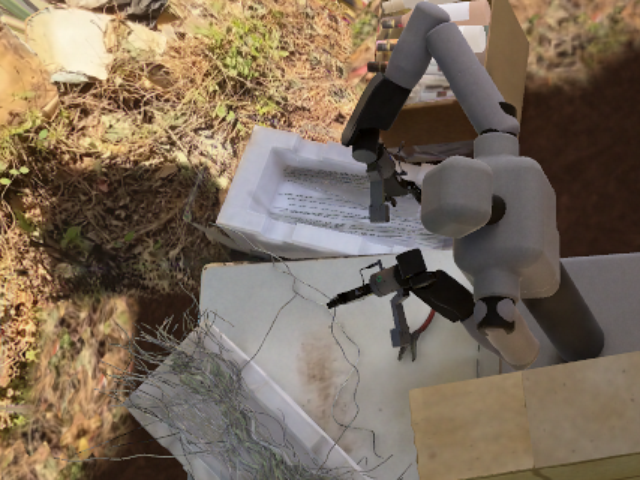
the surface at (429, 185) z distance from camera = 4.04 m
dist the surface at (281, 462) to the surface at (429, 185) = 0.82 m
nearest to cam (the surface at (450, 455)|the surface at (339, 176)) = The surface at (450, 455)
